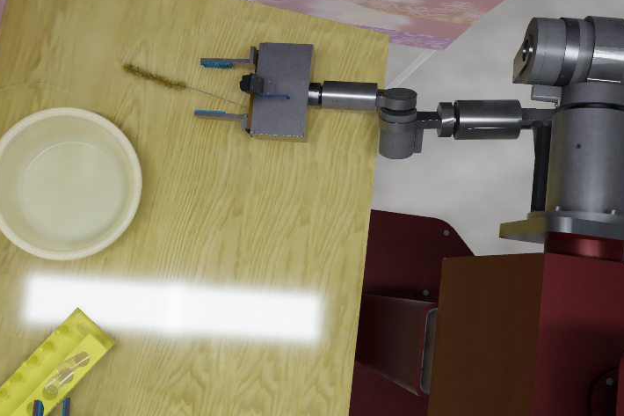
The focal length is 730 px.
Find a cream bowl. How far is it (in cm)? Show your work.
Position in the image: (38, 169)
Edge pixels: (63, 107), (63, 260)
Apparent span = 260 - 107 = 153 px
Physical span ≈ 22.7 cm
Depth = focal length · physical span / apparent span = 730 · 22.7 / 153 = 108.3 cm
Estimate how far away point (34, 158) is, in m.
1.162
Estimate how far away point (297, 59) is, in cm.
111.1
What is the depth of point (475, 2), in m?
1.139
